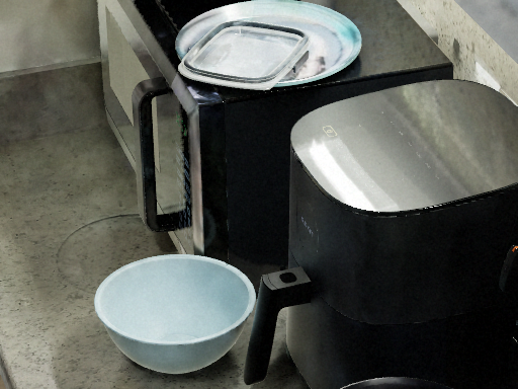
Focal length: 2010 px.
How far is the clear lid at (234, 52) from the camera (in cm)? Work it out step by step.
Real size: about 13.5 cm
Edge pixels: (190, 47), (304, 62)
Apparent size = sqrt((304 - 190)^2 + (62 - 47)^2) = 115 px
Distance from the camera = focal length * real size / apparent size = 2010 * 13.5 / 115 = 236.0 cm
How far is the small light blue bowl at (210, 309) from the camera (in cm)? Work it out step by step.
Real size: about 17.3 cm
Edge pixels: (97, 314), (249, 314)
Apparent size = 249 - 97 = 152 px
Distance from the camera = focal length * real size / apparent size = 2010 * 17.3 / 152 = 228.8 cm
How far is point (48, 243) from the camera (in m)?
2.57
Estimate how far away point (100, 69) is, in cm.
278.2
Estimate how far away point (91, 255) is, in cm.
254.0
